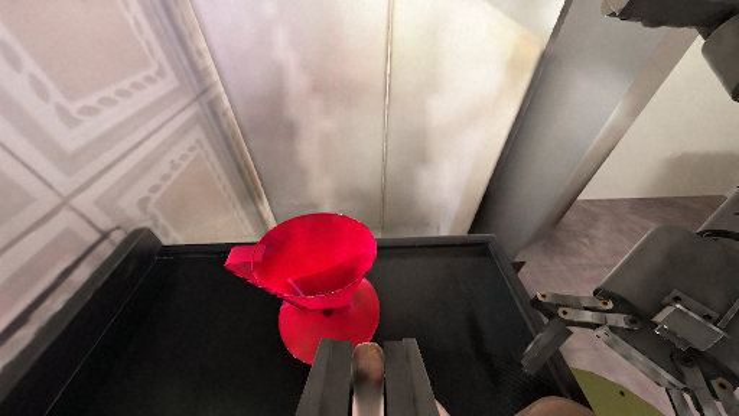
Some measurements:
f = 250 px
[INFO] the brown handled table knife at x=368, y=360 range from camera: 0.082 meters
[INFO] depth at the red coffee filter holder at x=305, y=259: 0.287 meters
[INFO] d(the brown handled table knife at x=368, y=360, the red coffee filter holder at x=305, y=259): 0.219 meters
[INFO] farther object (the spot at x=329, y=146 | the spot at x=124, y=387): the spot at x=329, y=146
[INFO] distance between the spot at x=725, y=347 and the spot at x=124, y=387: 0.540 meters
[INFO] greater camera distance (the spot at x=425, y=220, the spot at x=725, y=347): the spot at x=425, y=220
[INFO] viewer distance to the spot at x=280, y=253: 0.264 meters
